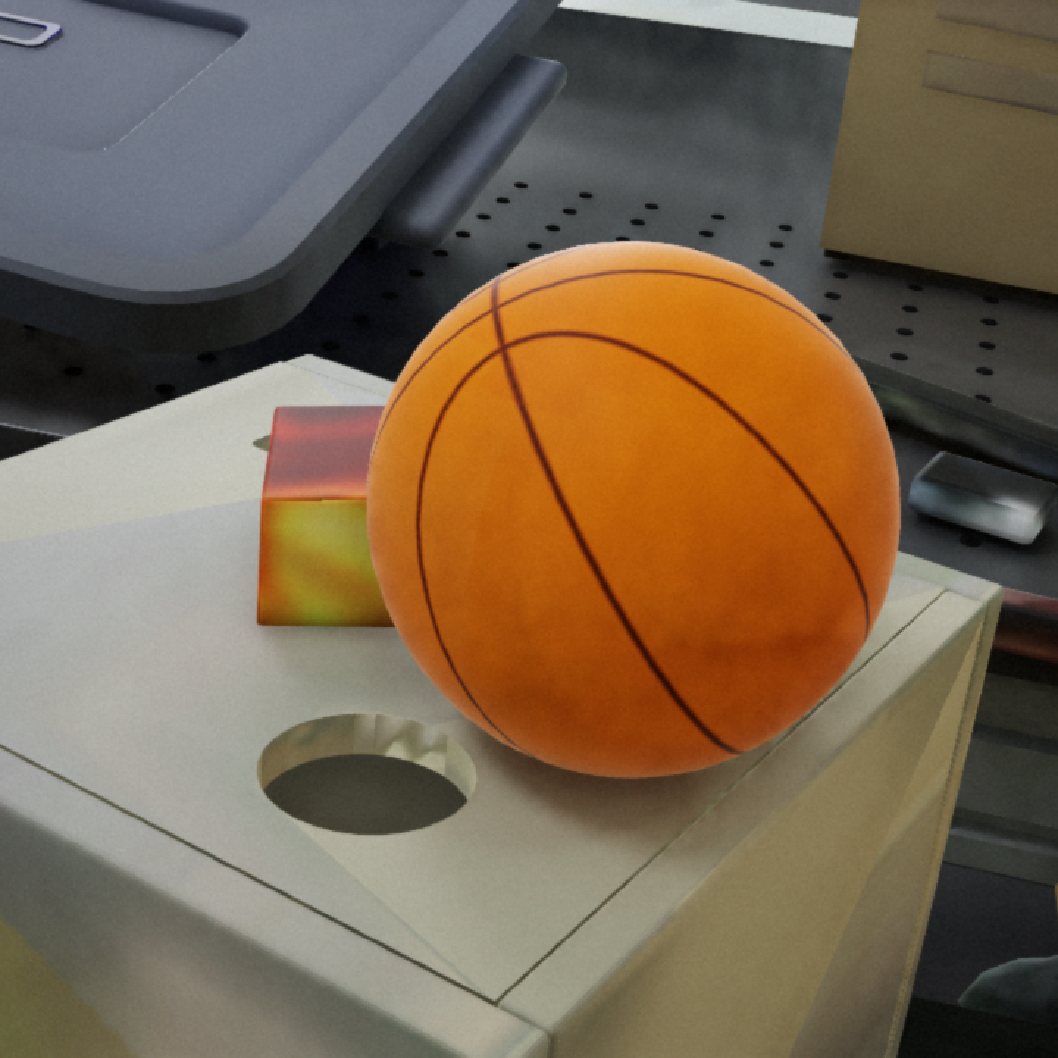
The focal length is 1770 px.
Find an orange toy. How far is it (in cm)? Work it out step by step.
Pixel: (723, 495)
Endpoints: (484, 285), (782, 731)
Size in the image = sqrt((782 - 484)^2 + (731 - 285)^2) = 536 px
Real size: about 6.0 cm
Distance = focal length * real size / size in the image = 1770 * 6.0 / 536 = 19.8 cm
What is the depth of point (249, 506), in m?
0.273
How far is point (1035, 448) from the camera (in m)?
0.436
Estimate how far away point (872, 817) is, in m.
0.248
